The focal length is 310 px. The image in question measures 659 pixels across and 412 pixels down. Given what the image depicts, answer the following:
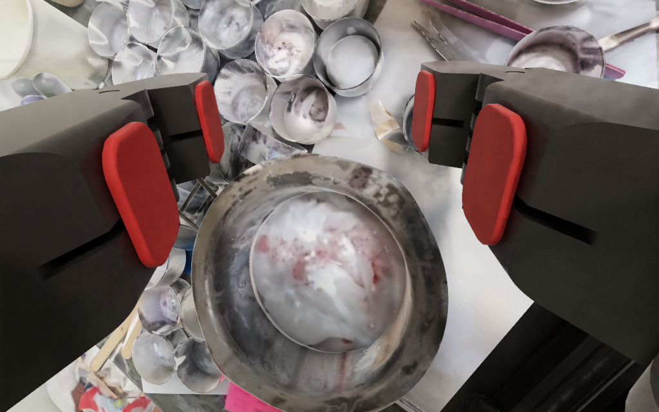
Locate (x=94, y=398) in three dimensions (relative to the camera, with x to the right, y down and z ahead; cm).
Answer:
(-37.0, 30.3, 49.0)

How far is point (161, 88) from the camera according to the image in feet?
0.374

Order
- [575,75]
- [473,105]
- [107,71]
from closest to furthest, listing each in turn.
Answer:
1. [575,75]
2. [473,105]
3. [107,71]

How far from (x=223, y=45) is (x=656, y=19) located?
0.252m

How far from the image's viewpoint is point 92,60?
0.817ft

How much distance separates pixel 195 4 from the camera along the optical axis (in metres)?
0.226

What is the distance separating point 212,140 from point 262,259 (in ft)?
0.317

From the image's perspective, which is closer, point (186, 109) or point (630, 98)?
point (630, 98)

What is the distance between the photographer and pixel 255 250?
20.7 cm

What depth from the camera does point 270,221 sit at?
0.670 ft

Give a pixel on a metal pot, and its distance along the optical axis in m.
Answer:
[295,374], 0.179 m

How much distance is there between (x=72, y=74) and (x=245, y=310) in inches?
8.98

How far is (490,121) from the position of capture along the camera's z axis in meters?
0.078

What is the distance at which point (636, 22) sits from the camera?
0.520 feet

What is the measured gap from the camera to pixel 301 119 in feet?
0.698

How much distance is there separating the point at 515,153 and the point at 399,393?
13.7 cm

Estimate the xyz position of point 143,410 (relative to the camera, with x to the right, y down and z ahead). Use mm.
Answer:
(-282, 310, 471)

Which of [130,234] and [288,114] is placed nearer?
[130,234]
